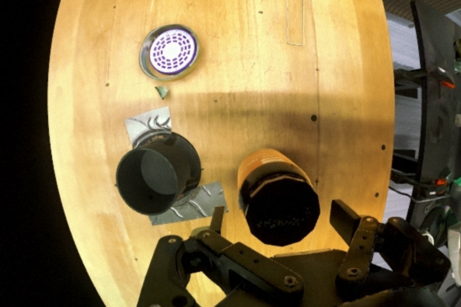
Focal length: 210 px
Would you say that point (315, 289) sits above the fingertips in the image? No.
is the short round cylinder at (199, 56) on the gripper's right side No.
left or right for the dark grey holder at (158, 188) Confirmed: left.
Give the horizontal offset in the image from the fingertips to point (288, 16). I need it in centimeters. Should be 4 cm right.
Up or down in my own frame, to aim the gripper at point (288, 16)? In the gripper's own frame, pointing straight at point (288, 16) requires the gripper to move up.
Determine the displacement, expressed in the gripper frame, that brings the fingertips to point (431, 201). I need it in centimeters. Using the gripper's own axes, the move from the fingertips to point (431, 201) is 40 cm right, 8 cm down and 13 cm forward.
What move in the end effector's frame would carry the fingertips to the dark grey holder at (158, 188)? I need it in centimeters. Go 15 cm left, 2 cm down and 11 cm forward.
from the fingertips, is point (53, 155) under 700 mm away Yes.
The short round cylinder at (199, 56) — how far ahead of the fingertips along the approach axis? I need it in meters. Roughly 0.11 m.
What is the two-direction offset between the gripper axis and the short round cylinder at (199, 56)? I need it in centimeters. To center the short round cylinder at (199, 56) on the tool axis, the gripper moves 8 cm left and 15 cm up.
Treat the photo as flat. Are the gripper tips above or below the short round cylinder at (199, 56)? The gripper tips appear below the short round cylinder at (199, 56) in the photo.
